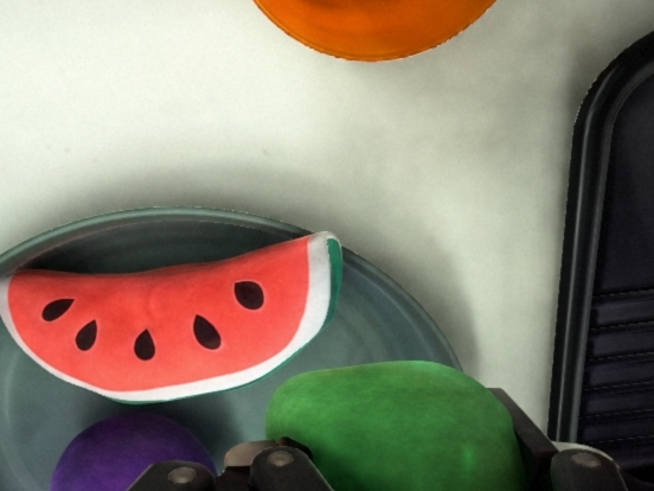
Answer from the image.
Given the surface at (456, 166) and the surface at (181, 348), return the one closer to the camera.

surface at (181, 348)

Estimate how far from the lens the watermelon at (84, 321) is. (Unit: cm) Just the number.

22.9

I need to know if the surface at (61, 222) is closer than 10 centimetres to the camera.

No.

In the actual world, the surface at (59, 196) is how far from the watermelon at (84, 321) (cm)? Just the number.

5.8

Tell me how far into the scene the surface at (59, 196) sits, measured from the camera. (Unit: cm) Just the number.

25.3

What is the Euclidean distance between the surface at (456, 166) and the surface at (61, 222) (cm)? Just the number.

16.6

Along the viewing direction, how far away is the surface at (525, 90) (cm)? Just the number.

25.6

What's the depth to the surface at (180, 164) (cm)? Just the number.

25.3

